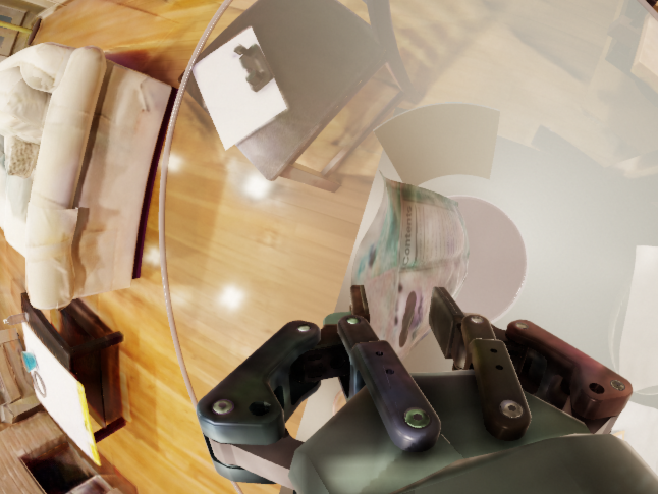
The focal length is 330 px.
(1) Tell me the gap between the fingertips and the point at (359,278). Give it in metres.
Solution: Roughly 0.025 m
(2) Hey, is the hand aimed at the point at (394,276) to within about 0.02 m?
Solution: Yes
(3) left or right to line up w/ the point at (398,296)?
Solution: Right
(4) If the hand keeps moving straight where it points, how far until the fingertips are level with the point at (394,276)? Give it in metres.
Solution: Roughly 0.047 m
(5) What is the forward (approach-axis) distance from the jaw tips to the point at (398,296)? Give it in metres.
Solution: Roughly 0.053 m
